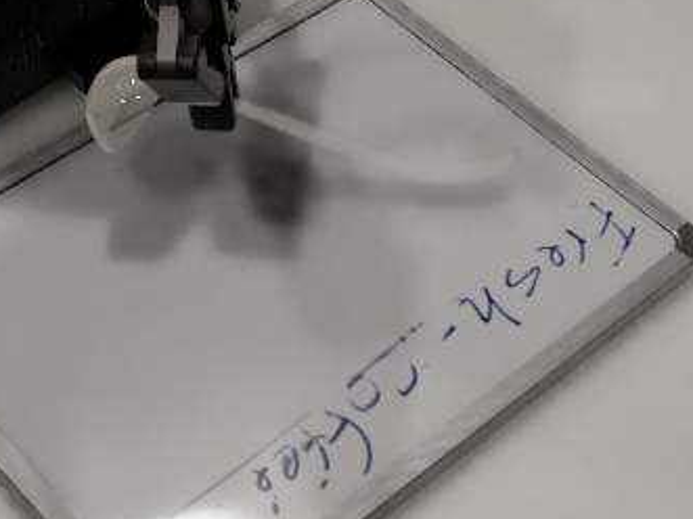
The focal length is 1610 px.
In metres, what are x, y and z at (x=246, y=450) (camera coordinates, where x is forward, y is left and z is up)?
(0.757, 0.047, -0.089)

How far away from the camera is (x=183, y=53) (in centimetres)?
71.9

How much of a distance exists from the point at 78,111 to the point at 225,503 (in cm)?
27.3

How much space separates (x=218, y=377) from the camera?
78.3cm

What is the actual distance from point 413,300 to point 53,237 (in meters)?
0.188

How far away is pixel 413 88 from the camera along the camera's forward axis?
91.1cm

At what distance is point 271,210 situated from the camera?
2.793ft

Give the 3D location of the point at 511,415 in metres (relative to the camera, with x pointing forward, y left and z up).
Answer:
(0.784, -0.081, -0.076)

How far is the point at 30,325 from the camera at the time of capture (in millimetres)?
798

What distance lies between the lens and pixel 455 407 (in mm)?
776

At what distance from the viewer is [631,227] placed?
85.2 centimetres

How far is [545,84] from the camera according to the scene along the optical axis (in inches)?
36.80

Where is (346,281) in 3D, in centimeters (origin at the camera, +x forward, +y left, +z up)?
(82.3, 0.0, -1.1)

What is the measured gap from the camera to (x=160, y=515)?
734 mm

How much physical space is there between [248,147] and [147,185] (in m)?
0.060
